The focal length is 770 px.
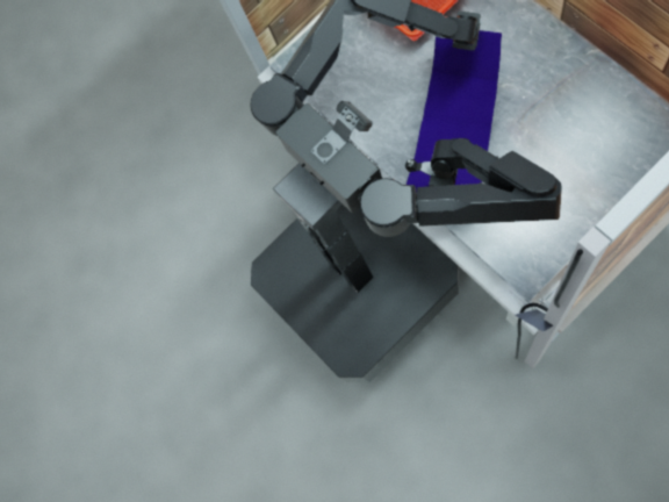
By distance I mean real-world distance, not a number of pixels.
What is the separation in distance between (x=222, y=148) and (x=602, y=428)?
6.227 feet

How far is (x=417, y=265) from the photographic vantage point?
2.816 metres

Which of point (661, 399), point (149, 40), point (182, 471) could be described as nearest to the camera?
point (661, 399)

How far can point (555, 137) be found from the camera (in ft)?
7.639

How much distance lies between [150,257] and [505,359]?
1517mm

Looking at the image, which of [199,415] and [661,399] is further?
[199,415]

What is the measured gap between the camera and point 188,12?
3.551 metres

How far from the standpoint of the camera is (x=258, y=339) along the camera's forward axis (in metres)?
3.105

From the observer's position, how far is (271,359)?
3.076 metres

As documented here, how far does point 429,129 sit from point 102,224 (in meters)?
1.650

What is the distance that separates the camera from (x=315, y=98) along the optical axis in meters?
2.492

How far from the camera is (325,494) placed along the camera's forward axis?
2.911m

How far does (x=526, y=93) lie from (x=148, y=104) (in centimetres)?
179.8

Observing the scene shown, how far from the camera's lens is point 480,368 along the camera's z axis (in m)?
2.935

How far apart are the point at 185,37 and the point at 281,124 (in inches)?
69.59

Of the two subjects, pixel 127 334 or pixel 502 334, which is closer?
pixel 502 334

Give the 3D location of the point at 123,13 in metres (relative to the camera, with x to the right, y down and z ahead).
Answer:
(-0.981, -1.105, 3.607)

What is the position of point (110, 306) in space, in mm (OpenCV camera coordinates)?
(-936, 231, 3245)

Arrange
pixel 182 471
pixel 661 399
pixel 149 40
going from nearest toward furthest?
pixel 661 399 → pixel 182 471 → pixel 149 40

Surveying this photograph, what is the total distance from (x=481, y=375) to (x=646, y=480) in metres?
0.675

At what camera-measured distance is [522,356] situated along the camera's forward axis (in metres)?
2.922

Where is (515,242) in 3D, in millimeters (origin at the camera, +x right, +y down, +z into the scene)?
(530, -26, 2268)
